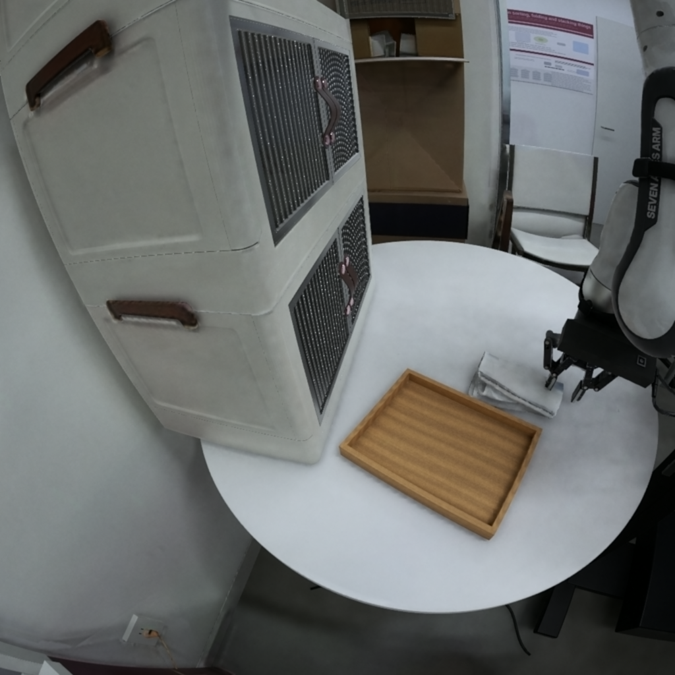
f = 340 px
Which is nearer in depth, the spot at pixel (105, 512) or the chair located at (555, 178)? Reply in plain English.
The spot at pixel (105, 512) is nearer the lens.
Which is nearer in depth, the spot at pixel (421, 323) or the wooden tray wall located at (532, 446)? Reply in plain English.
The wooden tray wall located at (532, 446) is nearer the lens.
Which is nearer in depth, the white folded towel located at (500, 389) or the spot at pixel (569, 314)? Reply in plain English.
The white folded towel located at (500, 389) is nearer the lens.
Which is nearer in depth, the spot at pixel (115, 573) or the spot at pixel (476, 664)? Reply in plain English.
The spot at pixel (115, 573) is nearer the lens.
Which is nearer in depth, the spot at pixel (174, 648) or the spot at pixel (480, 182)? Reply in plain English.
The spot at pixel (174, 648) is nearer the lens.
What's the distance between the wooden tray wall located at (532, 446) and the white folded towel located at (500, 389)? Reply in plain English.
My estimate is 10.3 centimeters.
